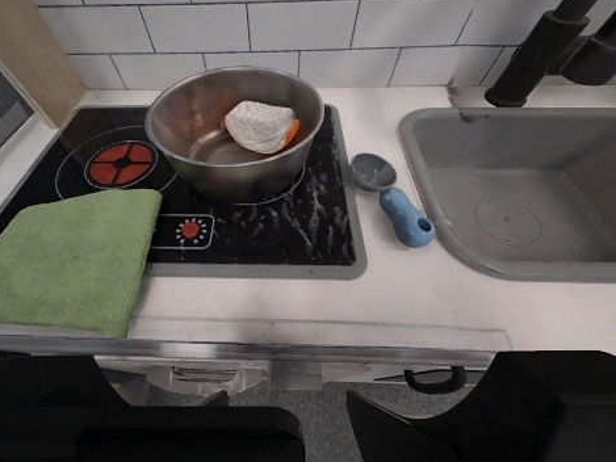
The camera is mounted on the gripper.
Between the point at (502, 240) and the blue handled spoon at (397, 206), the lens is nearest to the blue handled spoon at (397, 206).
The range from the camera to the point at (58, 193) is 16.7 centimetres.
Seen from the camera, the silver metal bowl at (174, 129) lies at a depth of 18.3 centimetres.
A straight line from the blue handled spoon at (397, 206) to the silver metal bowl at (174, 129) would be 17.7 centimetres long.
Out of the point at (254, 445) and the green napkin at (96, 284), the one further from the camera is the green napkin at (96, 284).
Seen from the camera, of the point at (432, 435) and the point at (256, 105) the further one is the point at (256, 105).
Of the two, the point at (221, 24) and the point at (414, 403), the farther is the point at (414, 403).
